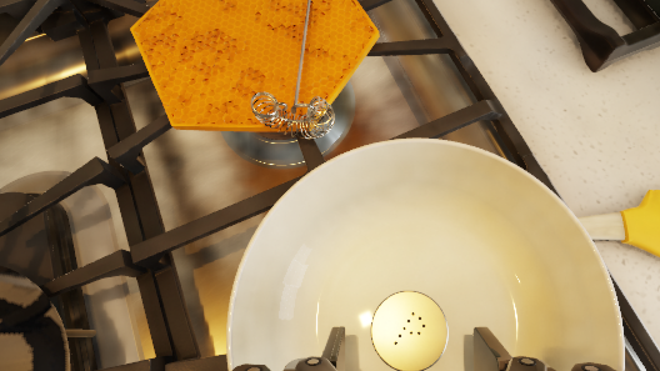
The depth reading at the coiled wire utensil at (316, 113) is 25.6 centimetres.
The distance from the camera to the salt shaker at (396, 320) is 16.2 centimetres.
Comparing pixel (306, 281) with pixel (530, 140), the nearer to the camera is pixel (306, 281).
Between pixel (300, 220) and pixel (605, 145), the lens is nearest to pixel (300, 220).
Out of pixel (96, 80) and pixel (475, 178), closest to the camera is pixel (475, 178).
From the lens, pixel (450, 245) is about 25.1 centimetres away.
